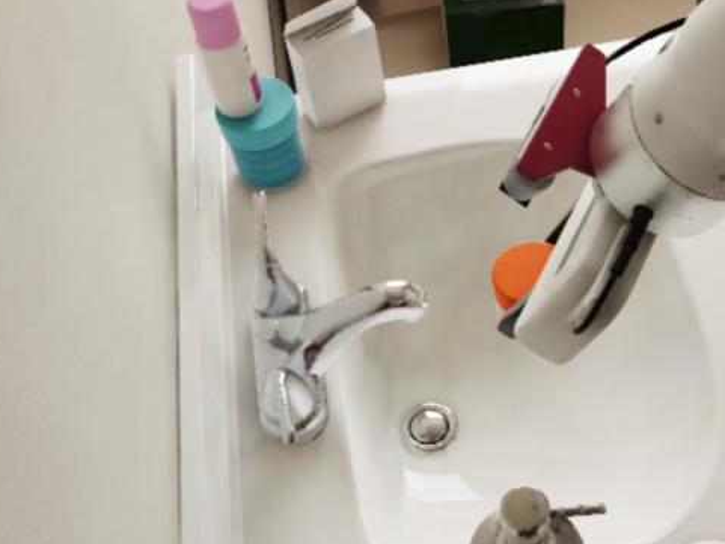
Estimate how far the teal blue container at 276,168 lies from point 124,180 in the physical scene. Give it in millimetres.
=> 221
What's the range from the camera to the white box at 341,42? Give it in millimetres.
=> 945
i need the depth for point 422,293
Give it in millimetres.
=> 802
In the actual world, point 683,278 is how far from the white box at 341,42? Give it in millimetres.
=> 355
